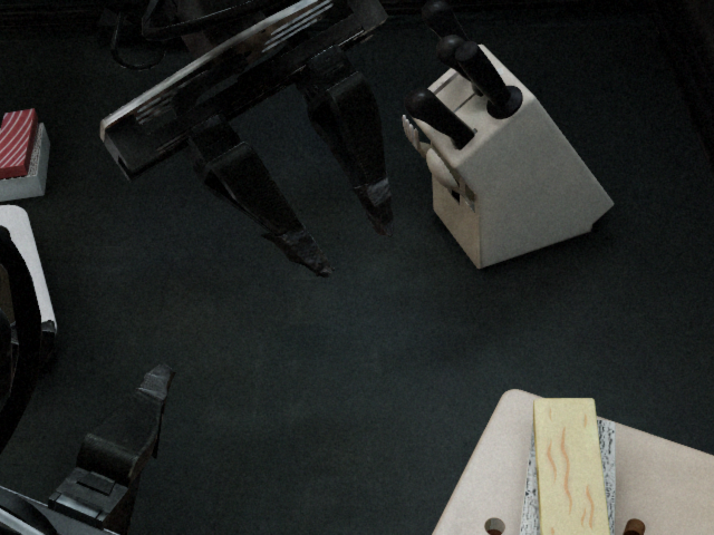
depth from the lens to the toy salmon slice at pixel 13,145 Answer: ~74.4 cm
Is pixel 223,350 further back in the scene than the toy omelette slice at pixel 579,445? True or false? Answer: True
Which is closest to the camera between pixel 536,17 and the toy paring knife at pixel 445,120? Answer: The toy paring knife at pixel 445,120
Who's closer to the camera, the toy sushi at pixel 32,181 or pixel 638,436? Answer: Pixel 638,436
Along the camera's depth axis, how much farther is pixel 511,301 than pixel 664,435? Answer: ~8.4 cm
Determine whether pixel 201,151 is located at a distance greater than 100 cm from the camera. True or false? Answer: False
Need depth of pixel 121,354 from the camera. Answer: ~62.7 cm
